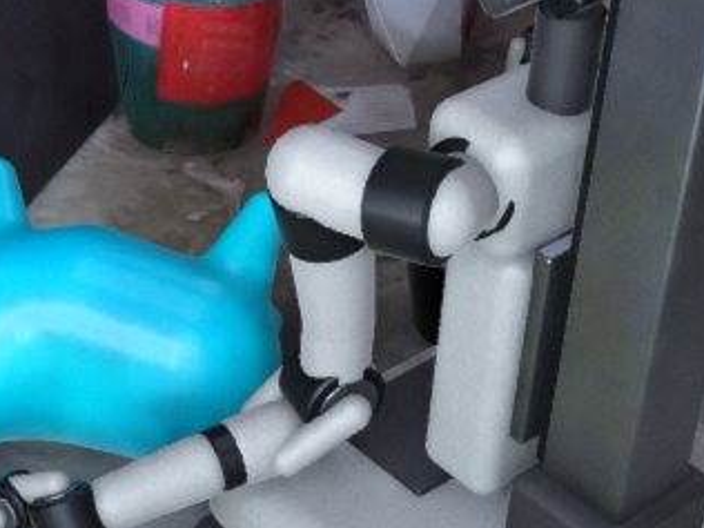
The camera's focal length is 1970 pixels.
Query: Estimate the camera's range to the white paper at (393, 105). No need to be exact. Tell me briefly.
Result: Looks like 10 ft.
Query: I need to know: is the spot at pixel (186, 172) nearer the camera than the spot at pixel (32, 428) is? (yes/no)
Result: no
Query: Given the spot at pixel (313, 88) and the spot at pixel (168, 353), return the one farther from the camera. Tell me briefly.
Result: It's the spot at pixel (313, 88).
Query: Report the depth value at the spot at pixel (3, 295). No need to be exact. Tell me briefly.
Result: Close to 7 ft.
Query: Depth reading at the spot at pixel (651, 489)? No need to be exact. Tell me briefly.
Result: Looks like 6 ft.
